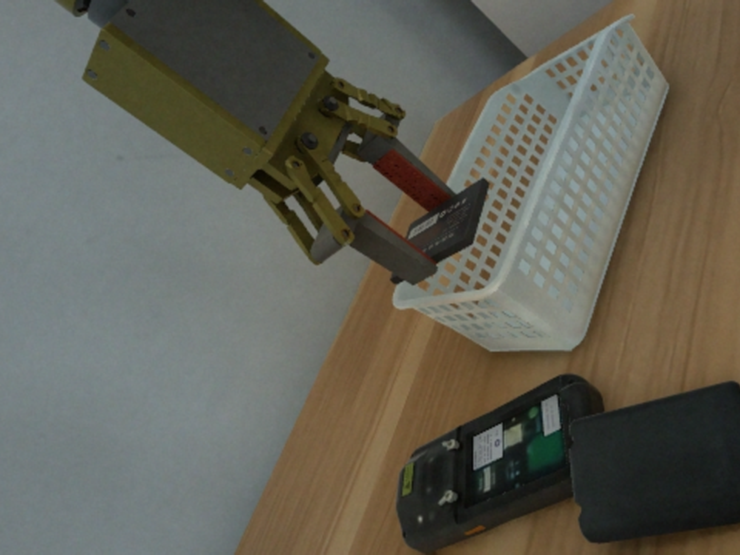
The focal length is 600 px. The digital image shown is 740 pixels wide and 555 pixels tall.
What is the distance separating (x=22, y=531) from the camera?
0.54m

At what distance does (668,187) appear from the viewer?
403 mm

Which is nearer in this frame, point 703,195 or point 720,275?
point 720,275

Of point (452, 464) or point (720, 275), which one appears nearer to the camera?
point (720, 275)

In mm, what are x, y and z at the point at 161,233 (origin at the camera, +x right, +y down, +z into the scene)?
(-223, -47, 657)

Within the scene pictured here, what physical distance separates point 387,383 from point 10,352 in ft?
1.13

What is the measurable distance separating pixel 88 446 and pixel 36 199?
0.795 ft

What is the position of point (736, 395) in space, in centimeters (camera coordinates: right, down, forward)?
(17.0, 5.5, 27.1)

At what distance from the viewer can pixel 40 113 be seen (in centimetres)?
62.0

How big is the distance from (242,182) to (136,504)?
40.4 centimetres

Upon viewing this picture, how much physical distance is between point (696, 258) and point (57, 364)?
21.52 inches

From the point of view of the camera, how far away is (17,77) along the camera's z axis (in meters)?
0.62

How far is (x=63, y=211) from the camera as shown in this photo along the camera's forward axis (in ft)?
2.01

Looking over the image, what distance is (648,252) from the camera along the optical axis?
0.38m

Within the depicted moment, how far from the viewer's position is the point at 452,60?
0.95 m

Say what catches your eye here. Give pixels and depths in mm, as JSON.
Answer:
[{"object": "white plastic basket", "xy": [597, 147], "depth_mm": 409}, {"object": "black battery cover", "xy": [622, 477], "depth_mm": 281}]

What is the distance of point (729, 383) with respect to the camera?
0.909 ft
